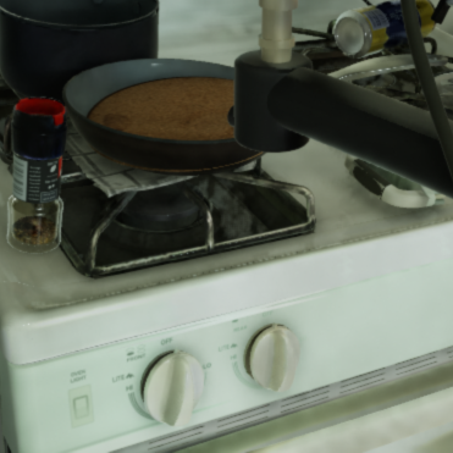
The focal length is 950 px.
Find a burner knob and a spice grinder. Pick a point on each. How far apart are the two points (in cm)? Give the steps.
Burner knob: pixel (266, 344), depth ≈ 76.7 cm
Spice grinder: pixel (43, 232), depth ≈ 74.8 cm
Offset in the image plane ≈ 19.8 cm
Depth offset = 76.7 − 74.8 = 1.9 cm
Distance = √(offset in the image plane² + depth offset²) = √(19.8² + 1.9²) = 19.9 cm
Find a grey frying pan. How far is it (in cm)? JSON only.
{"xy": [108, 141], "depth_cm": 78.5}
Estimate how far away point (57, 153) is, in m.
0.72
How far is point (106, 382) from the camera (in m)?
0.72
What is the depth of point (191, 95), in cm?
90.8
